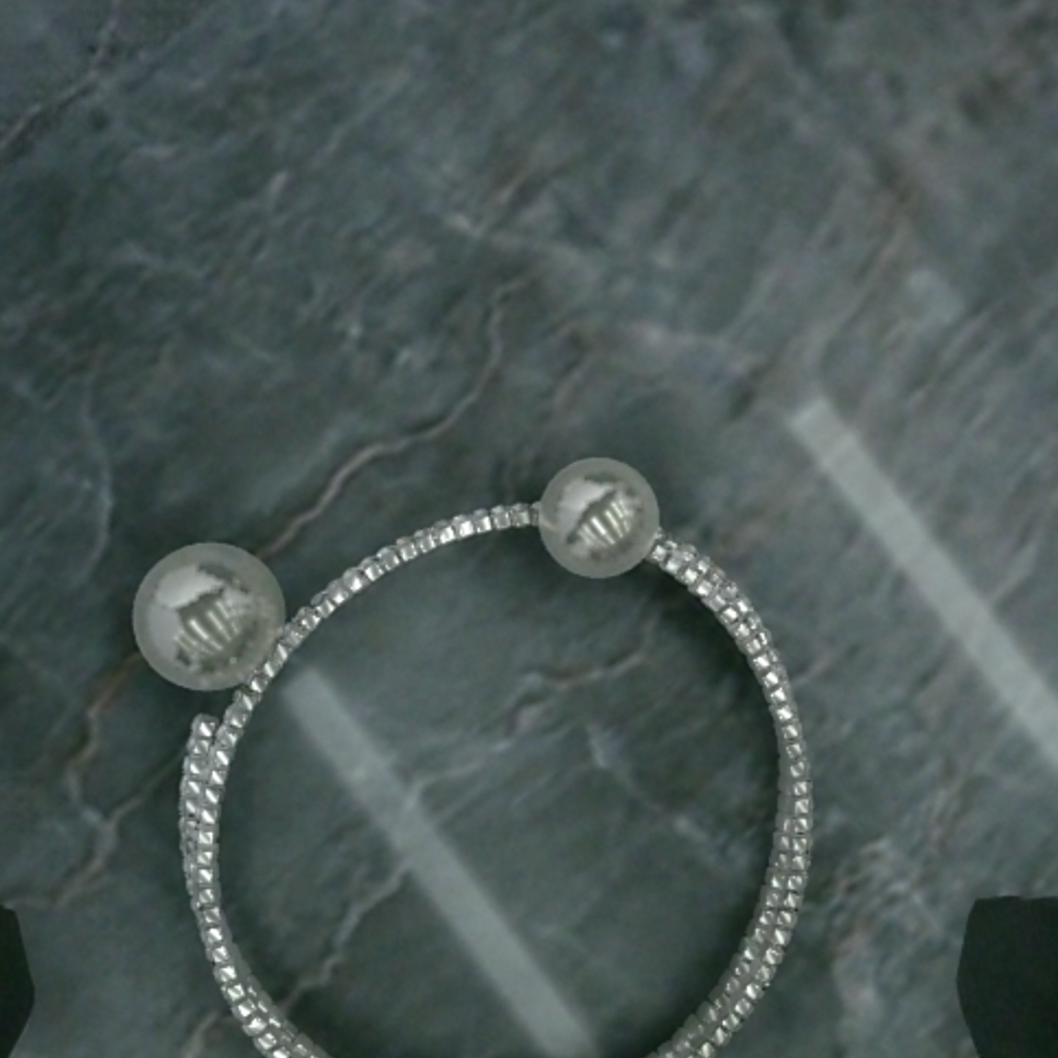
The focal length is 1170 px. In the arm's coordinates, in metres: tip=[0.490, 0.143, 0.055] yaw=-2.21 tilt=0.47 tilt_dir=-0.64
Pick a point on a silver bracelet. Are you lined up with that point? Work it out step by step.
Silver bracelet: pixel (224, 631)
Spot straight below the gripper: (489, 823)
Error right in the picture ≈ -0.025 m
Error up in the picture ≈ 0.022 m
Picture right, in the arm's axes = (cos(yaw), sin(yaw)) = (cos(-2.21), sin(-2.21)) = (-0.597, -0.803)
Picture up, in the arm's axes = (-sin(yaw), cos(yaw)) = (0.803, -0.597)
Move = error right * picture right + error up * picture up = -0.025 * (-0.597, -0.803) + 0.022 * (0.803, -0.597) = (0.033, 0.007) m
Goal = tip + move = (0.490, 0.143) + (0.033, 0.007) = (0.523, 0.150) m
Length of the move = sqrt(0.033^2 + 0.007^2) = 0.034 m
Lined up (within 0.02 m)? 0.034 >= 0.02, so no
